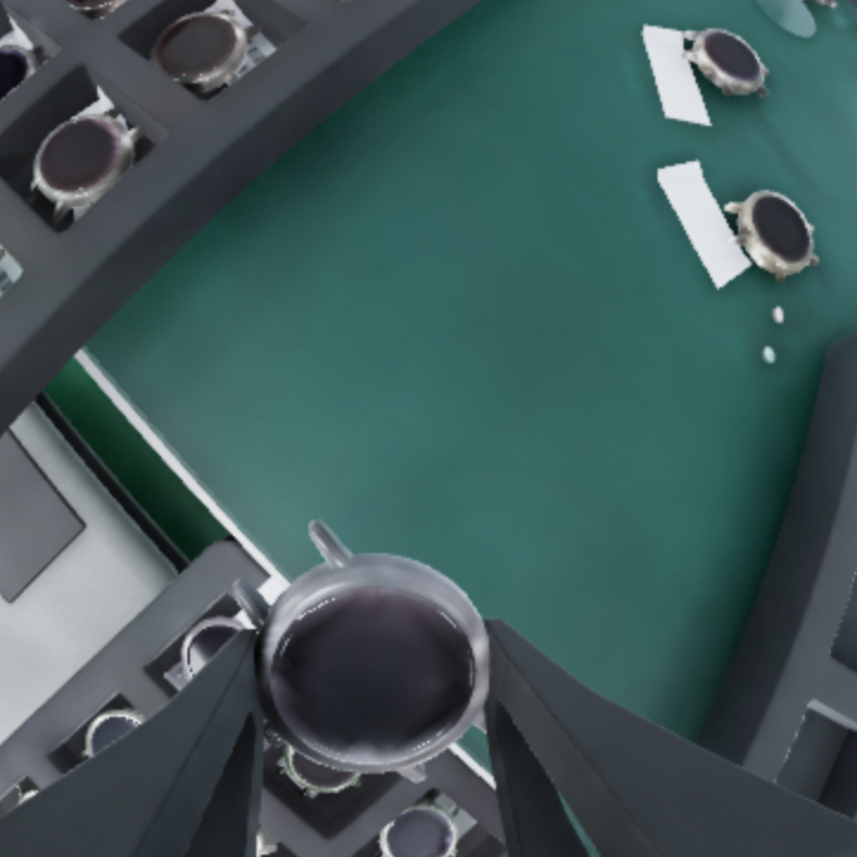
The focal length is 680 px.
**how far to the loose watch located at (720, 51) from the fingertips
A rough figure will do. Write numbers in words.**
thirty-three centimetres

